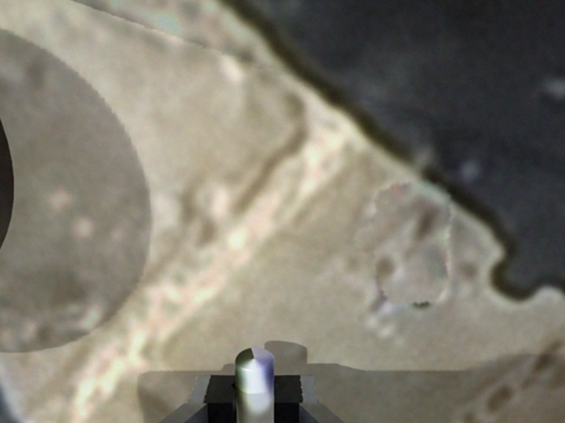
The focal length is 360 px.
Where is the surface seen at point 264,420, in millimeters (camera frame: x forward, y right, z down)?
(126, -6, 74)

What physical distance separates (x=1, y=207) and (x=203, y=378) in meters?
0.088

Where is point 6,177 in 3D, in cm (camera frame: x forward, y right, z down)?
(11.4, -9.0, -1.1)

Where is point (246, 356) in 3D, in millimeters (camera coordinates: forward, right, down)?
(126, -13, 51)

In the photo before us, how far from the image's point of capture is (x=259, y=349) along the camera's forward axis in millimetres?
129

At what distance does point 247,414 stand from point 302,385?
0.022 m

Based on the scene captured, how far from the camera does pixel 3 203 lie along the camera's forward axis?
11.5cm

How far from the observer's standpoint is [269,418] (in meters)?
0.128

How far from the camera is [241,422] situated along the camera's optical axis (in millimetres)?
126

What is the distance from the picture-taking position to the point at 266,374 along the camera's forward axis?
12.1cm

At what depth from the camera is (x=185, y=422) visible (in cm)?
10.6

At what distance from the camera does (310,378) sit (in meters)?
0.128

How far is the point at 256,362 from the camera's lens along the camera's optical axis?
0.123 m

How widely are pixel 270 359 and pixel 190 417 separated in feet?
0.102

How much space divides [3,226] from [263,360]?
0.099 metres

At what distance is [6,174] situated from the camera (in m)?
0.114

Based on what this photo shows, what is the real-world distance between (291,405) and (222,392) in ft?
0.077

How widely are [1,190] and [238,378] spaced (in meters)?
0.099

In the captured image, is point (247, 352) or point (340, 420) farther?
point (247, 352)
